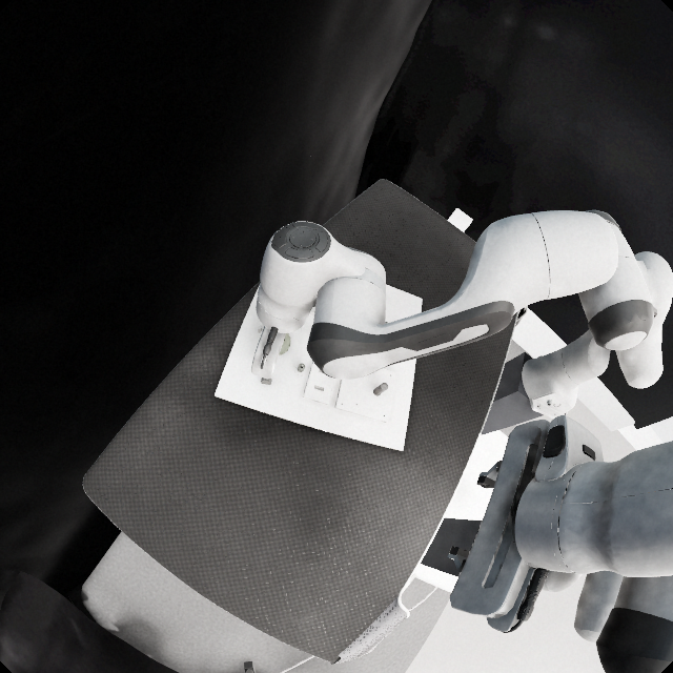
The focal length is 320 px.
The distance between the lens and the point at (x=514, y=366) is 85.4 centimeters.
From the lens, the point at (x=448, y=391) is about 70.8 centimeters away.
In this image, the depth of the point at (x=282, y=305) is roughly 43.2 centimeters.
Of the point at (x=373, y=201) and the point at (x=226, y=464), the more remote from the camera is the point at (x=373, y=201).
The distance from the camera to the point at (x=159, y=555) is 41.1 centimeters.
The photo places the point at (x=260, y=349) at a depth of 48.5 centimeters.
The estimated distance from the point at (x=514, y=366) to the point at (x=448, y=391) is 30.9 centimeters.
